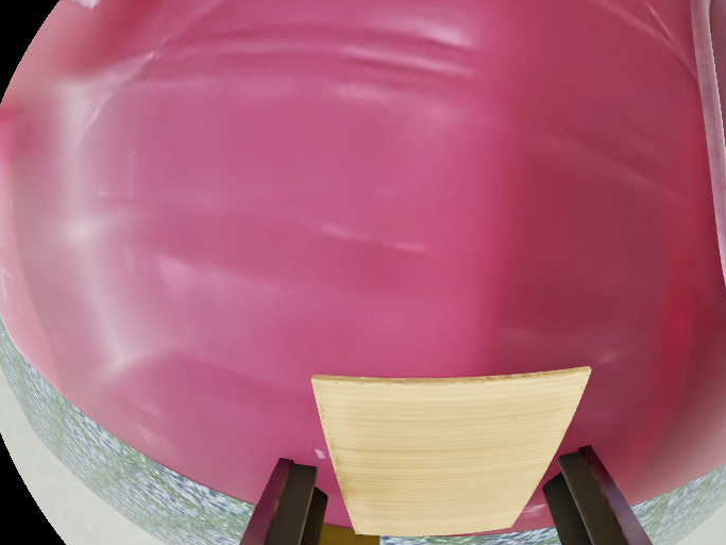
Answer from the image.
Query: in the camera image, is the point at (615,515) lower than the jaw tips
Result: yes
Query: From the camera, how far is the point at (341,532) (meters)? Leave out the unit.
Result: 0.254
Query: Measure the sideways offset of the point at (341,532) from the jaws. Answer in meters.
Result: left by 0.087
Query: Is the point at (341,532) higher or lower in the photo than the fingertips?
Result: lower
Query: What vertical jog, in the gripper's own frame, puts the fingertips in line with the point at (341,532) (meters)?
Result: down by 0.286
